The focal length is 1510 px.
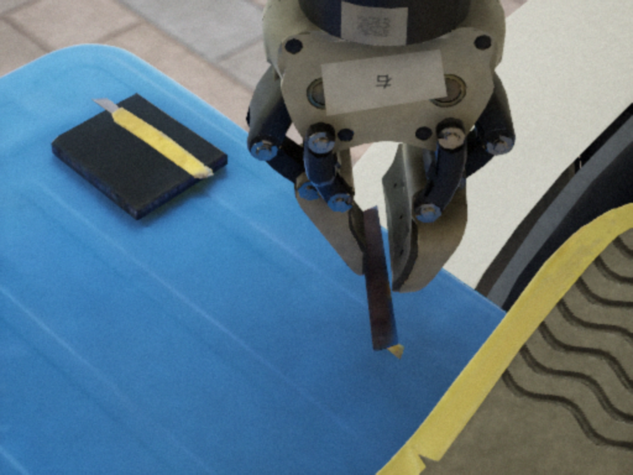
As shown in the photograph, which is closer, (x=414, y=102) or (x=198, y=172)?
(x=414, y=102)

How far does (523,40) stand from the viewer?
1.019 meters

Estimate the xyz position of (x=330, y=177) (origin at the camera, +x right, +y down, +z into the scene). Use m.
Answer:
(0.005, -0.020, 0.506)

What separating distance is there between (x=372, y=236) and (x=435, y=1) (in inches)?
5.58

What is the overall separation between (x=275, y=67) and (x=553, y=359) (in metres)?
0.135

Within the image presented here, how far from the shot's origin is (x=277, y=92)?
0.499 meters

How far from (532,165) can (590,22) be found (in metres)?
0.167

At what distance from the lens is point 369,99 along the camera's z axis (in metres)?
0.490

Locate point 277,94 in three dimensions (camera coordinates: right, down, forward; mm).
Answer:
(-13, -47, 499)

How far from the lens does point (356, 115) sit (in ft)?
1.623

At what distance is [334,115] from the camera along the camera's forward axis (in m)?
0.494

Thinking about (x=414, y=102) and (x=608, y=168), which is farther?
(x=608, y=168)

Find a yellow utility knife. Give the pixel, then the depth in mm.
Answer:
(193, 165), 656 mm

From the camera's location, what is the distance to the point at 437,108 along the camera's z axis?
0.494m

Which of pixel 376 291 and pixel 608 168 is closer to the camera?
pixel 376 291

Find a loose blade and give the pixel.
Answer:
[375, 298]

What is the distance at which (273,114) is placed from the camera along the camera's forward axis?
50.1cm

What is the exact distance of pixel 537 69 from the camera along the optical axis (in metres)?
0.979

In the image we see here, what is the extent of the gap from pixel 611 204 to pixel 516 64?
0.130 m
